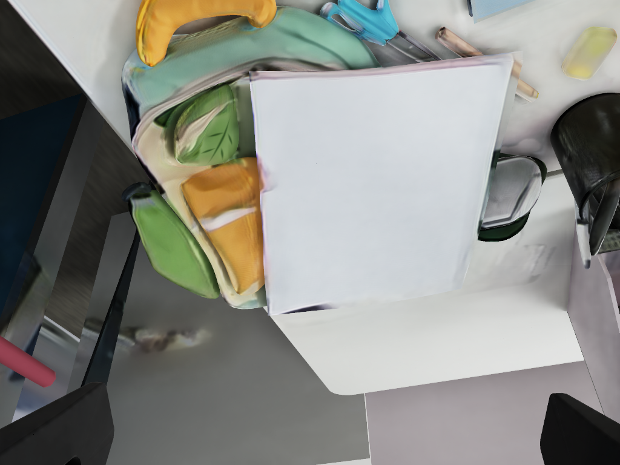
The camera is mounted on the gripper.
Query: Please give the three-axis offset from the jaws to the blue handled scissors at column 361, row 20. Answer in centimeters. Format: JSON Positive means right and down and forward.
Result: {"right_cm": 2.2, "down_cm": -6.0, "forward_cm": 36.1}
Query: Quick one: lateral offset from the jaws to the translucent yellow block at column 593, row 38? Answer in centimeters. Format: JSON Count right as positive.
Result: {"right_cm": 20.6}
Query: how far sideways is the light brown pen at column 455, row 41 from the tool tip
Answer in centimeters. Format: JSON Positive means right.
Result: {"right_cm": 9.8}
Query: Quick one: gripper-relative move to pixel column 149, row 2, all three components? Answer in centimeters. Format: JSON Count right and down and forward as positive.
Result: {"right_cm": -12.8, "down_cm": -7.3, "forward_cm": 32.3}
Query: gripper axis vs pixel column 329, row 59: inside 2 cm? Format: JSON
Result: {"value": false}
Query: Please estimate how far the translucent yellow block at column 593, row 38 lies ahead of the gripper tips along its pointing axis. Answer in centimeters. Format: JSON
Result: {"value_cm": 37.7}
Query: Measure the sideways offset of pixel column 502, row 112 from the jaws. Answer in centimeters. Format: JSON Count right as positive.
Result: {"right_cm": 14.6}
